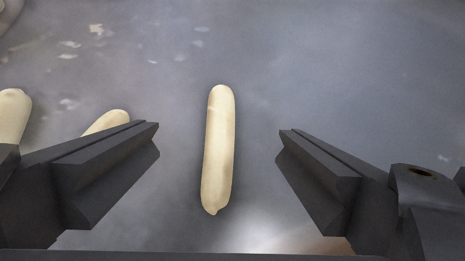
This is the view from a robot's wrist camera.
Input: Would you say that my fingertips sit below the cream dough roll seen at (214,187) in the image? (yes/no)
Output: No.
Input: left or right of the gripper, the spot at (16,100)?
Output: Going by the photo, left.
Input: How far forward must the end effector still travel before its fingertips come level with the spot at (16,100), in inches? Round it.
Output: 2 inches.
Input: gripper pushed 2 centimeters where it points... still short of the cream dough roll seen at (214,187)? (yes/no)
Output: No
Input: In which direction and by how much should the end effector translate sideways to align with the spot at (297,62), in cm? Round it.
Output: About 9 centimeters right, I think.
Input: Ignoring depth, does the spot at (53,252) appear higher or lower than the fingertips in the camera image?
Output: In the camera image, the spot at (53,252) appears lower than the fingertips.
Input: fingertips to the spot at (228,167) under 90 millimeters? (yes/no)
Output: Yes
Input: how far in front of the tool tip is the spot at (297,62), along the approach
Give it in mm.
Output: Approximately 112 millimeters.
